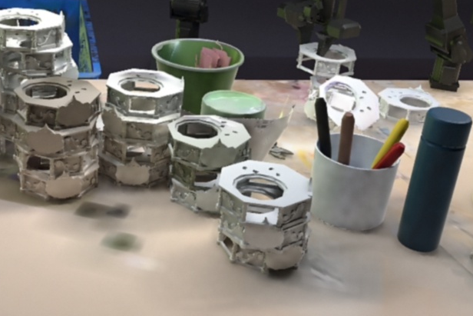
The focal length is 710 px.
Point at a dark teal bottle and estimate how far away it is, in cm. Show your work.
Pixel: (441, 136)
Edges: (416, 250), (451, 108)
Size in pixels = sqrt((451 - 416)**2 + (250 - 108)**2) = 146 px
Physical size ~ 20.5 cm
Distance from the camera = focal length * physical size / size in pixels = 710 * 20.5 / 146 = 99.7 cm
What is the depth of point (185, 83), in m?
1.240
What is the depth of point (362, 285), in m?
0.911
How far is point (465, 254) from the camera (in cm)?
100.2
